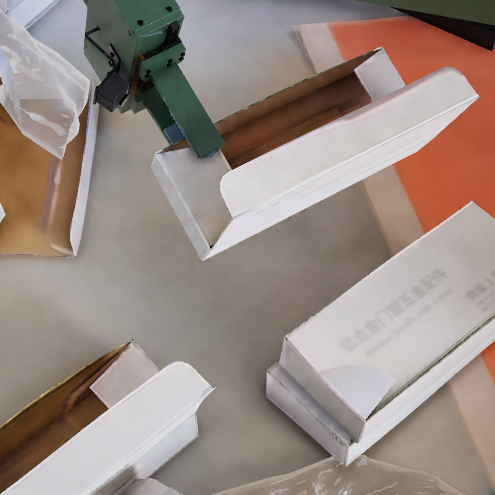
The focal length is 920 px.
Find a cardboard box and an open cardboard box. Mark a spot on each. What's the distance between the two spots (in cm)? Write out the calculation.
Cardboard box: at (415, 344), depth: about 71.8 cm
Open cardboard box: at (374, 111), depth: about 67.2 cm
Gap in the image plane: about 18.2 cm
Depth gap = 71.8 - 67.2 = 4.6 cm
Total distance = sqrt(gap in the image plane^2 + depth gap^2) = sqrt(18.2^2 + 4.6^2) = 18.8 cm
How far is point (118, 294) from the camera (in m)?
0.865
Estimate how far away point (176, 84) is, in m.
0.743
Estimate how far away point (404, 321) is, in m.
0.729
